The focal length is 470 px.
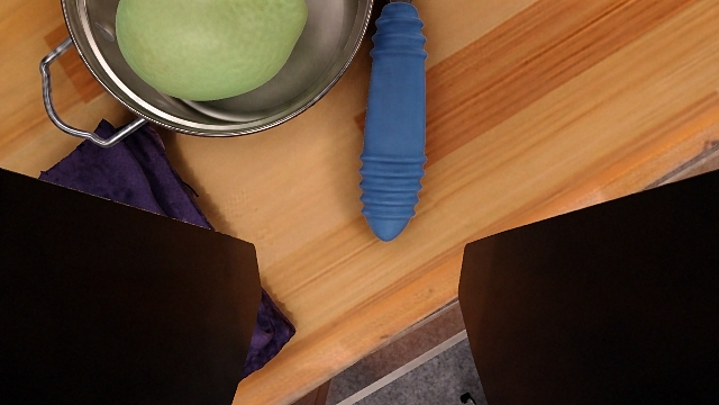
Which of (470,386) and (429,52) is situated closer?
(429,52)

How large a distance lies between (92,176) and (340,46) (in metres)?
0.102

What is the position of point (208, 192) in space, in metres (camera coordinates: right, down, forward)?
(-0.059, -0.004, 0.183)

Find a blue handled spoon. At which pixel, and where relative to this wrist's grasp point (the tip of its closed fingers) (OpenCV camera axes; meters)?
[393,185], offset (0.012, -0.017, 0.083)

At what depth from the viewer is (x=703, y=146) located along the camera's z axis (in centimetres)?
17.2

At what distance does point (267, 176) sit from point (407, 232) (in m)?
0.058

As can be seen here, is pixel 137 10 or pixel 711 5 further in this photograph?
pixel 711 5

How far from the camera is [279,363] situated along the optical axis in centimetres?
18.6

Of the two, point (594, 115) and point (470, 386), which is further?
point (470, 386)

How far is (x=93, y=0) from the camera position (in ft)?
0.513

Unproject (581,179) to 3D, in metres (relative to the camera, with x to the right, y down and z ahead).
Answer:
(0.083, -0.009, 0.175)

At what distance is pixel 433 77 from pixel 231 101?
7.7 cm

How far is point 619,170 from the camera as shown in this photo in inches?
6.87

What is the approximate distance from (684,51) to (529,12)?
0.058 metres

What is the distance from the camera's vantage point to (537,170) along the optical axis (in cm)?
17.6

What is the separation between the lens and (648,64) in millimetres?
171

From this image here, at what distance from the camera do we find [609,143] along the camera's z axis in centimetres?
17.4

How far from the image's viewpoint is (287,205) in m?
0.182
